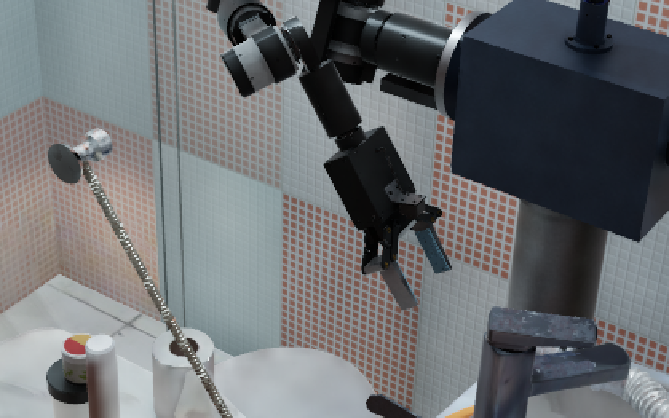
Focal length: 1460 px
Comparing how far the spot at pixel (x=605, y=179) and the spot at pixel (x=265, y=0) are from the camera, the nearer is the spot at pixel (x=605, y=179).
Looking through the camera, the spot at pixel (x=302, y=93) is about 3.03 m away.
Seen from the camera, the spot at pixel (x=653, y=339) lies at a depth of 2.79 m.
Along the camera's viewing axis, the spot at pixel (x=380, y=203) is 1.75 m out.
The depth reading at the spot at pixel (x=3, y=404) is 2.20 m.
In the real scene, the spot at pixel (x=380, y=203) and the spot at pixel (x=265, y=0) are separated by 1.31 m, point to point.
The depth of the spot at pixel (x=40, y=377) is 2.25 m.
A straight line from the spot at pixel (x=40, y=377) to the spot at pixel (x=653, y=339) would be 1.20 m long.
